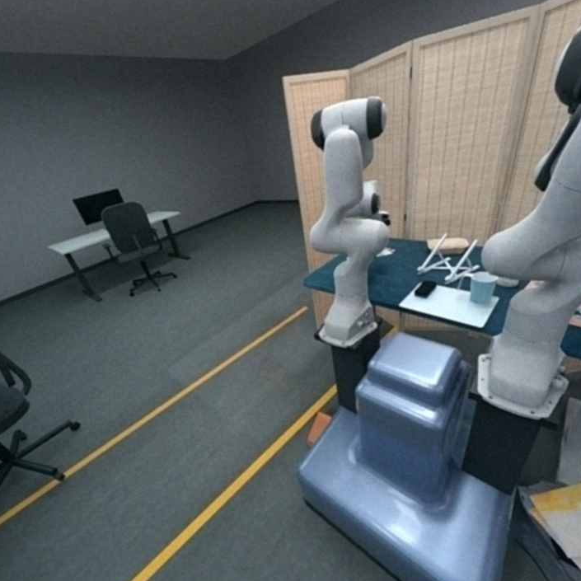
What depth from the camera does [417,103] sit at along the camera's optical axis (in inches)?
57.24

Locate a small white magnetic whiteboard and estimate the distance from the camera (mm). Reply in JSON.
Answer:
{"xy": [456, 308], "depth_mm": 1050}

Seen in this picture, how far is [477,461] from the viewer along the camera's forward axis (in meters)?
0.90

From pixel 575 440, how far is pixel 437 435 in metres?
1.00

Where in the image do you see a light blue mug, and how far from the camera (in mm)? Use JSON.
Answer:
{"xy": [488, 283], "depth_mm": 994}

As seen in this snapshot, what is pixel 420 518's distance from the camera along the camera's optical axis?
867 millimetres

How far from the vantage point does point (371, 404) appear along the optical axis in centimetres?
84.5

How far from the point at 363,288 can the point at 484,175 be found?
1137mm

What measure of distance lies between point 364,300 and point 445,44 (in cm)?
129.0

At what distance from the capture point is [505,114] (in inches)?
54.66

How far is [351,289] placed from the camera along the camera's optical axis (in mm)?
946

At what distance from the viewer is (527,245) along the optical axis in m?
0.56

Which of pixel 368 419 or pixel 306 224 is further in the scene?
pixel 306 224

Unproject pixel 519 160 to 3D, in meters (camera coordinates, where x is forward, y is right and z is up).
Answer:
(1.421, 1.140, 0.641)

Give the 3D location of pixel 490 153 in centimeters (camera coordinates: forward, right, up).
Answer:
(147.2, 103.3, 69.7)

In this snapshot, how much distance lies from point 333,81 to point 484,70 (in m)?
0.78

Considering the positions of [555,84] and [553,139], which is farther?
[553,139]

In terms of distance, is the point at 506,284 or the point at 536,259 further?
the point at 506,284

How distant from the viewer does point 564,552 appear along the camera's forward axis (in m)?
0.89

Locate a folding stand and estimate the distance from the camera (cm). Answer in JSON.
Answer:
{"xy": [424, 269], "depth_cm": 133.3}
